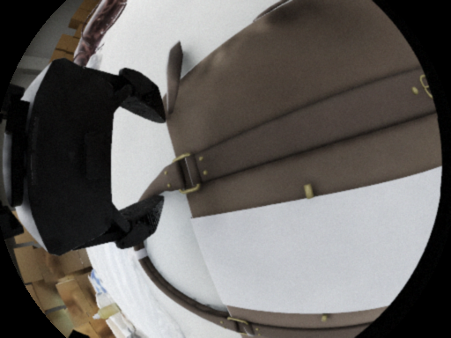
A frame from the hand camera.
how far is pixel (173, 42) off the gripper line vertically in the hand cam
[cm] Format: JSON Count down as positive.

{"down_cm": -19.7}

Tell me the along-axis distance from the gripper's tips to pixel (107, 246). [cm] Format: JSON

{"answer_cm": 12.9}

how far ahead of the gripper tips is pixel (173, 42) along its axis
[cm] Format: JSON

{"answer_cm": 0.7}

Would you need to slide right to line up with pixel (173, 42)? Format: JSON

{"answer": false}

